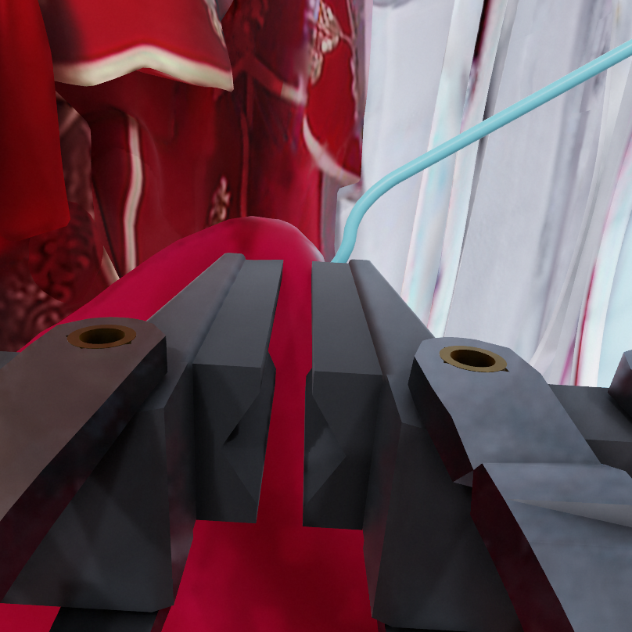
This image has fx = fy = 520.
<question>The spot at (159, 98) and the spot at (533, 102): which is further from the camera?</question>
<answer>The spot at (159, 98)</answer>
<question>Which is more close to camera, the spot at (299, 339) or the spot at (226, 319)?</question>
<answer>The spot at (226, 319)</answer>
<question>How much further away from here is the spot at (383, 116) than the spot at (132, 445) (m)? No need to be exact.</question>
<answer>0.40 m</answer>
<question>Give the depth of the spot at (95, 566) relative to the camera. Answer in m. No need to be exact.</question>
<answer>0.05 m</answer>
